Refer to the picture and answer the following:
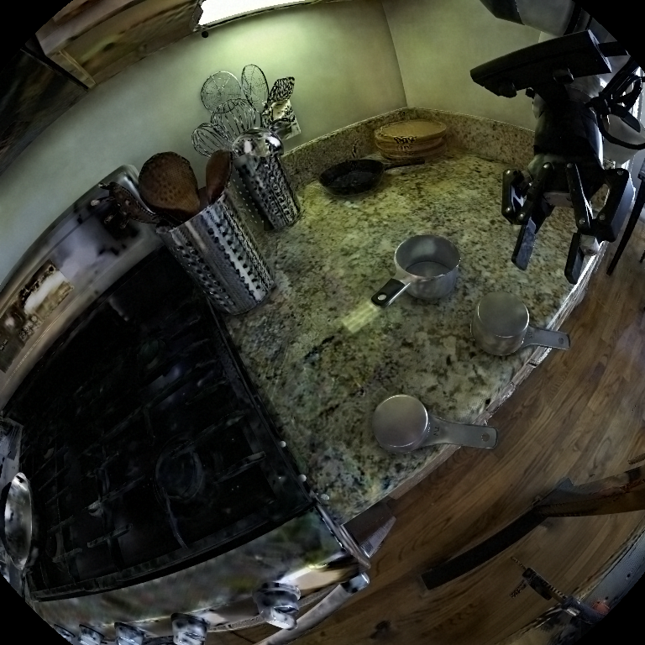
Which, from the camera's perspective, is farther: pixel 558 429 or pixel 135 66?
pixel 558 429

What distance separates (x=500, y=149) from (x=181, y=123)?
74.8 centimetres

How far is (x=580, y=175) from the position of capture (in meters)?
0.140

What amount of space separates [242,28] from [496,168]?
672 millimetres

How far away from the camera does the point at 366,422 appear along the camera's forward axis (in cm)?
28.2

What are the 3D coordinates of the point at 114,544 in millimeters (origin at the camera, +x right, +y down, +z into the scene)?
(-284, 304, 221)

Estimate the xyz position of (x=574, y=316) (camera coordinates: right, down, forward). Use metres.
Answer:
(1.374, -0.034, 1.095)

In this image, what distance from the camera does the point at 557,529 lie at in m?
0.606

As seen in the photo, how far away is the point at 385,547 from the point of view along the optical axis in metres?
0.820

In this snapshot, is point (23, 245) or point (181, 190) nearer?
point (181, 190)

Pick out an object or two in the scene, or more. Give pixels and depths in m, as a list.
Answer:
- black stove [270, 450]: 0.269 m
- small silver measuring cup [399, 436]: 0.237 m
- brown wooden spoon [174, 190]: 0.335 m
- silver utensil holder [234, 300]: 0.413 m

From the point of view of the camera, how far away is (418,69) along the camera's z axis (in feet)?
1.736

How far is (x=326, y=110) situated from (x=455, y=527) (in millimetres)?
1435

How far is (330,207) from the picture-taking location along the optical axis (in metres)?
0.566

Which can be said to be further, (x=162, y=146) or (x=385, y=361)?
(x=162, y=146)

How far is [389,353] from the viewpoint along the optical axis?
32.3 cm

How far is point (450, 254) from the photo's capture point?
0.353 m

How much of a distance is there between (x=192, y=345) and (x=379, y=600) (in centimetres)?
113.9
